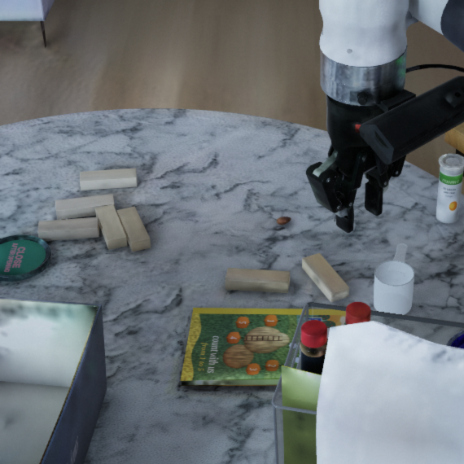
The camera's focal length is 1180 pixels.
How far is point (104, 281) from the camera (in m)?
1.420
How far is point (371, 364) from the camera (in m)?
0.984
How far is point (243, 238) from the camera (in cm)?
148.3
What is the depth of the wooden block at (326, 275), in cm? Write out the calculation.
Physical size ≈ 2.8 cm
Edge pixels: (316, 284), (334, 269)
Size in the image = √((334 - 316)² + (284 - 269)²) = 23 px
Depth = focal length × physical size / size in the image = 1180 × 2.8 / 23 = 143.7 cm
